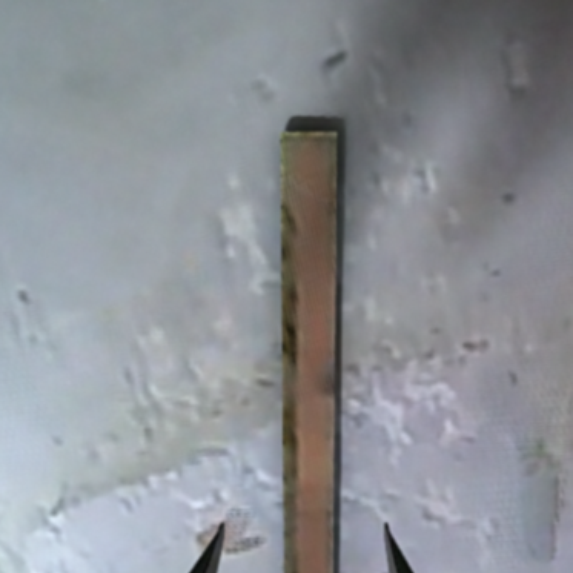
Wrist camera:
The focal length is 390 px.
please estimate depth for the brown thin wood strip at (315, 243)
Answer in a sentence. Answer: The estimated depth of the brown thin wood strip at (315, 243) from the camera is 15.4 centimetres.
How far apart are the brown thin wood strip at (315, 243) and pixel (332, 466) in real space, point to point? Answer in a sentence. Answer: As the crow flies, the brown thin wood strip at (315, 243) to pixel (332, 466) is 10.1 centimetres.
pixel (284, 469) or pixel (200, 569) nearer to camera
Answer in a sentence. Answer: In the depth comparison of pixel (284, 469) and pixel (200, 569), the closer one is pixel (200, 569).
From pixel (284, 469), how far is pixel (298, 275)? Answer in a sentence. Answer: The actual distance between pixel (284, 469) and pixel (298, 275) is close to 8.9 centimetres.
